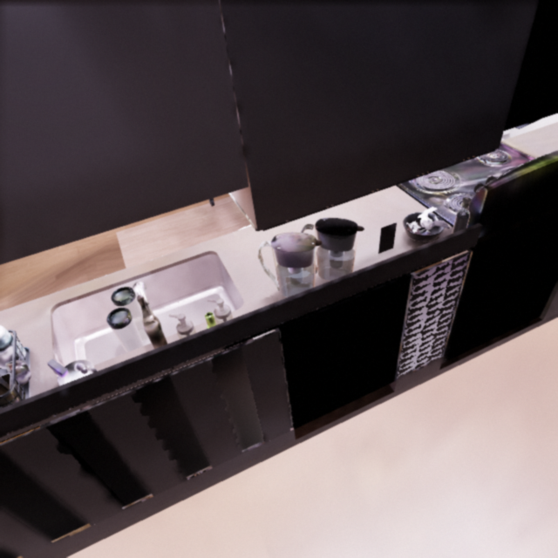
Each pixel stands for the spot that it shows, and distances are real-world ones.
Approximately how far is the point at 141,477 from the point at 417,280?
1440 mm

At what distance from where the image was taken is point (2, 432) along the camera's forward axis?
133.1cm

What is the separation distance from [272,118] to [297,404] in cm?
137.3

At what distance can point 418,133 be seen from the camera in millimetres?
1303

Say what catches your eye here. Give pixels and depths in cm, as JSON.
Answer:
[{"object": "dark dish", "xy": [438, 232], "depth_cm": 186.8}, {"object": "translucent container", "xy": [134, 341], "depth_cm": 169.1}, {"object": "water pitcher", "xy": [287, 251], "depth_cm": 148.8}]

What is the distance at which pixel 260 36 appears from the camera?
944 millimetres

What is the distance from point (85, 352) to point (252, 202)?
1.139 meters

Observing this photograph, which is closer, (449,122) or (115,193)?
(115,193)

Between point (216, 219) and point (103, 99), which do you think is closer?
point (103, 99)

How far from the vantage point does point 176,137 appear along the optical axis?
1.003 meters

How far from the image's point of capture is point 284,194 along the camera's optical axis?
1230 mm

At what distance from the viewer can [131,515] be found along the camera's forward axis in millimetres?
1968

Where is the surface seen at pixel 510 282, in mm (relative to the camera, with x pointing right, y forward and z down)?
(1186, 2173, 16)

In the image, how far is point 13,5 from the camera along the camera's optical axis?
0.746m

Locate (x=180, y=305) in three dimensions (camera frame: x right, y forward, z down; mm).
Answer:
(-465, 2010, 126)

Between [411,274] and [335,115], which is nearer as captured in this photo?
[335,115]

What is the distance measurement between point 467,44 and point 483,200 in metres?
0.674

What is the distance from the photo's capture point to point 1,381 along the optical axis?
1.356 metres
